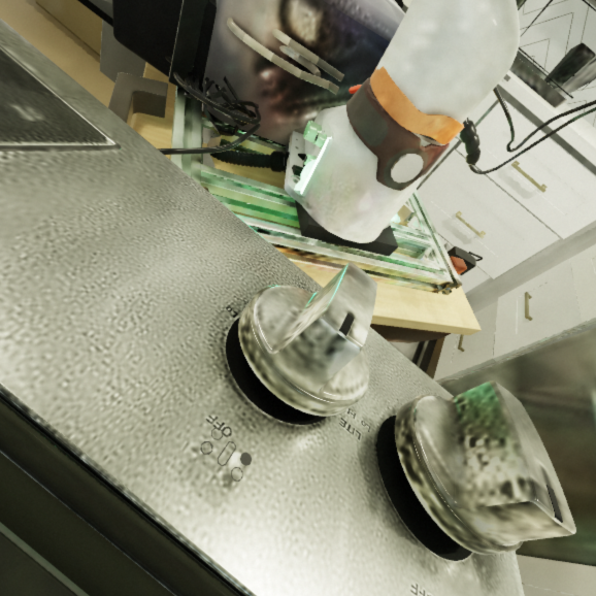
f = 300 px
Camera-to-point at 27,297 range? 7.9 centimeters.
From the camera, how far is the range knob at 493,463? 8.8 centimeters.
What's the depth to the point at 358,541? 8.3 centimeters.
Is the point at 158,126 or the point at 494,341 the nearer one? The point at 158,126.
the point at 482,145 or the point at 497,14 nearer to camera The point at 497,14.
